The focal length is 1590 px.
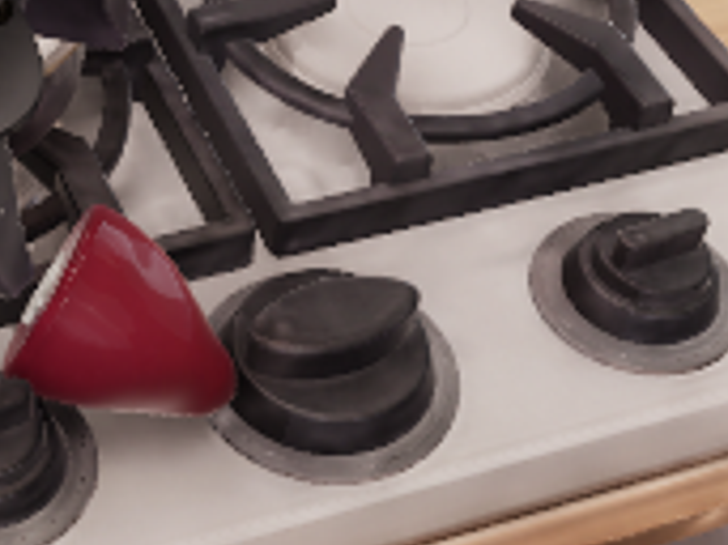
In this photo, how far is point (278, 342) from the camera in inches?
13.08

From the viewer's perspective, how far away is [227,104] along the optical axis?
0.39m

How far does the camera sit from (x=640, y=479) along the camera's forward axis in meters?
0.36

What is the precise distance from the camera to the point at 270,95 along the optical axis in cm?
41.5

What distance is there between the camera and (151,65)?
399 mm

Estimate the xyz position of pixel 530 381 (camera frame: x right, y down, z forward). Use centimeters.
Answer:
(3.6, 2.4, 36.3)

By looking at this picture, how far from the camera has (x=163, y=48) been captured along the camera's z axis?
1.373ft

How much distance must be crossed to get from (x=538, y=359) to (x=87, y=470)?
106mm

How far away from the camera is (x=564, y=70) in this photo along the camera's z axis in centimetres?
43.7

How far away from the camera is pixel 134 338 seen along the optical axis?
0.32m

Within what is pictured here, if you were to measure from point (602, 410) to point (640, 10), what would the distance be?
138mm

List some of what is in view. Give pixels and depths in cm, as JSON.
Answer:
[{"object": "stove knob", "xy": [342, 372], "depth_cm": 34.1}]

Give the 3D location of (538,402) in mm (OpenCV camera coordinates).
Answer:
(37, 29, 360)

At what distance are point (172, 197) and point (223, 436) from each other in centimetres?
7.3
